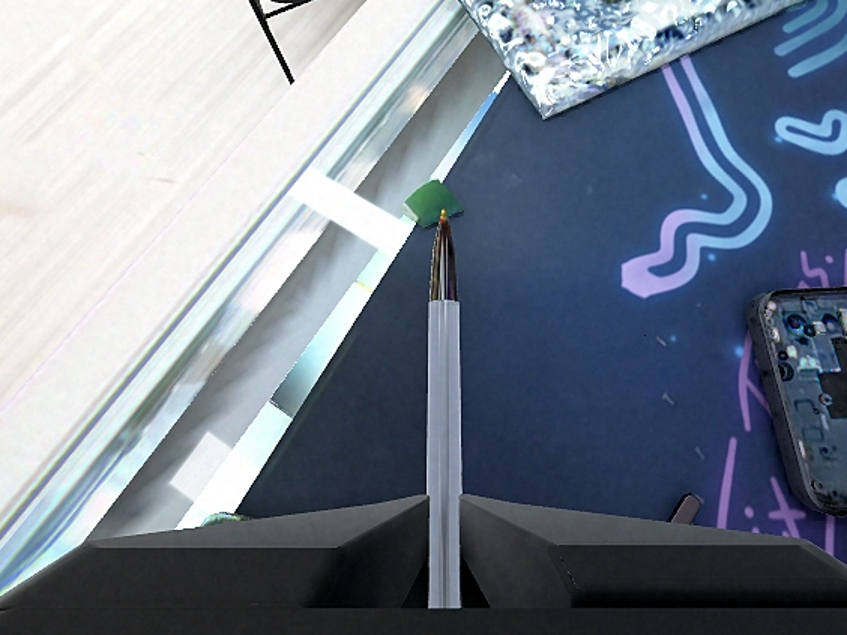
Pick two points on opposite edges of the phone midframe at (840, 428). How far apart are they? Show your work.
Actual size: about 7.8 cm
Edges: (834, 286), (845, 516)
Size in the image = sqrt((845 - 834)^2 + (516 - 286)^2) = 230 px
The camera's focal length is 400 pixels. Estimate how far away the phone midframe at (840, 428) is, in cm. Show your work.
Depth = focal length * actual size / size in the image = 400 * 7.8 / 230 = 13.6 cm
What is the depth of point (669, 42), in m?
0.181
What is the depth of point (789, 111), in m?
0.180
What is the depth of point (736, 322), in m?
0.154
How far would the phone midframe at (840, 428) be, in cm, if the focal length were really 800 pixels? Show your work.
Depth = focal length * actual size / size in the image = 800 * 7.8 / 230 = 27.1 cm
